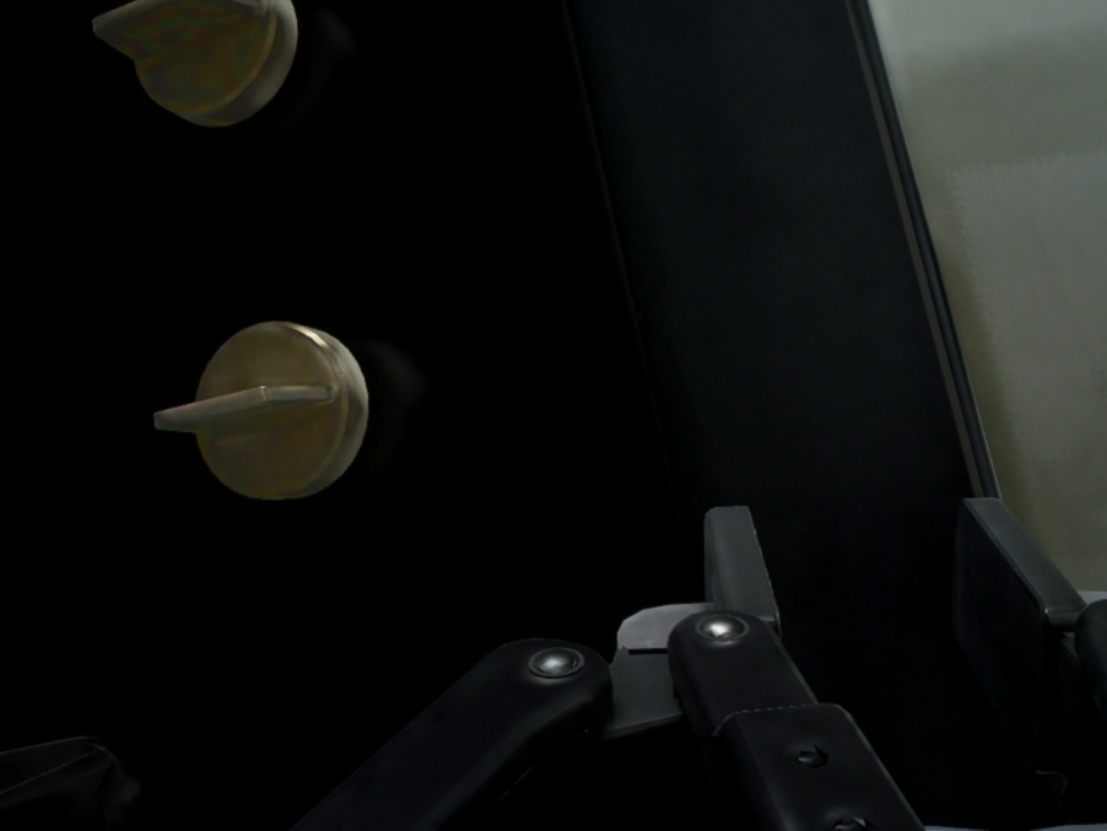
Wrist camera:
To grasp the knob at x=293, y=443, the gripper must open about 4.2 centimetres.
From the lens, the knob at x=293, y=443 is about 25.3 centimetres away.
